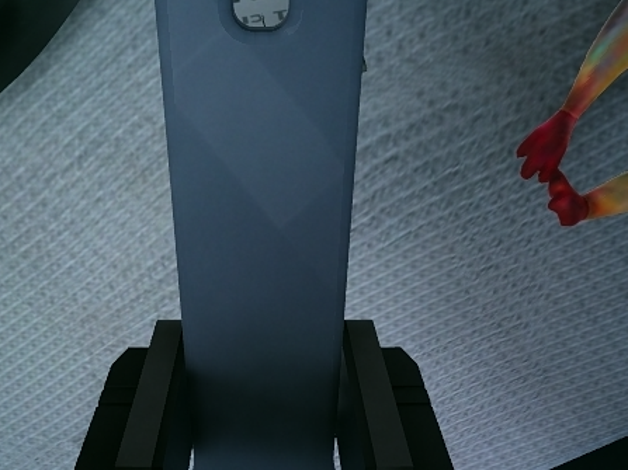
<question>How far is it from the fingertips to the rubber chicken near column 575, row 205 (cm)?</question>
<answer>18.1 centimeters.</answer>
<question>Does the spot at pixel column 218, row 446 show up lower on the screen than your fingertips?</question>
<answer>Yes.</answer>
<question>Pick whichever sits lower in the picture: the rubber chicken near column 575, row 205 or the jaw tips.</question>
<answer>The jaw tips.</answer>
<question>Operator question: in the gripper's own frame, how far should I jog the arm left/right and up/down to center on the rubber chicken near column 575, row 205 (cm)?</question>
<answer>Right by 12.2 centimeters and down by 2.6 centimeters.</answer>
